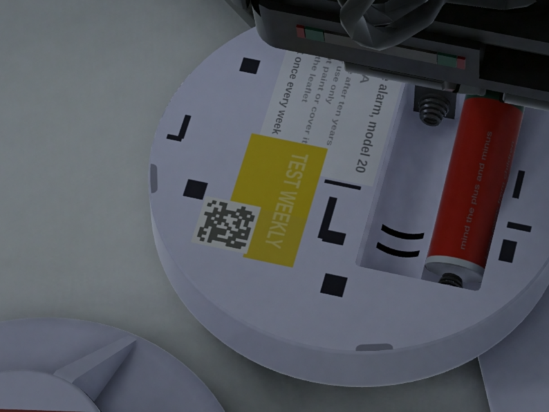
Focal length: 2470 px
The surface at (147,389) closer than 50in to the lens?
=> yes
Which sits further from the lens, the surface at (417,2) or the surface at (363,262)?
=> That's the surface at (363,262).
How much distance separates the camera from the surface at (71,201)? Use inches. Round it.
=> 24in or so.
Could you estimate how far the surface at (56,168) is from the camera? Use inches. Round it.
=> 24in or so.
What's the length of the vector from the surface at (344,384) to the surface at (417,2)? Use inches. Round it.
=> Straight line: 6in.
